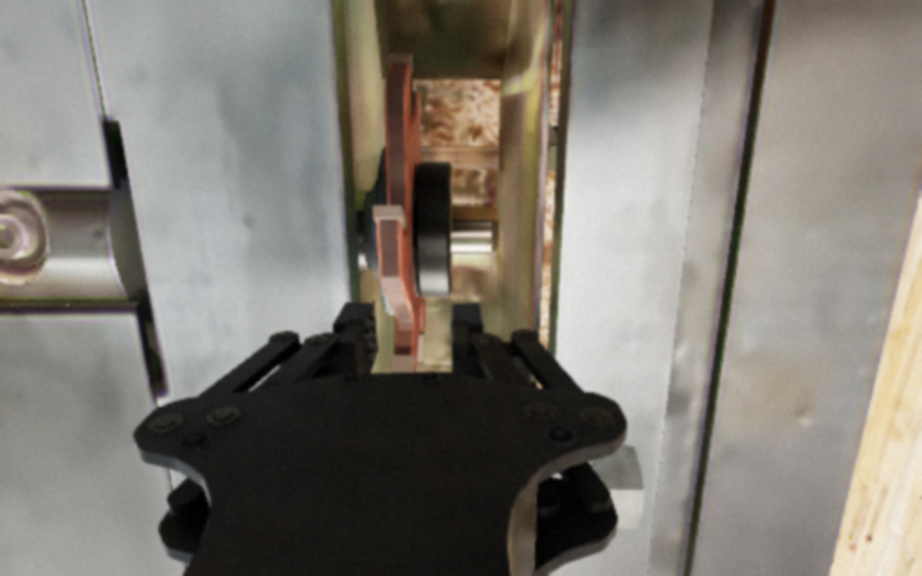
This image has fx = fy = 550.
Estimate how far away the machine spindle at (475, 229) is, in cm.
27.5
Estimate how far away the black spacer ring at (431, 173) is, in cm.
26.1
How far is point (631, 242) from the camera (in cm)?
23.0
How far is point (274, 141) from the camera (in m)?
0.22
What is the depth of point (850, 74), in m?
0.21
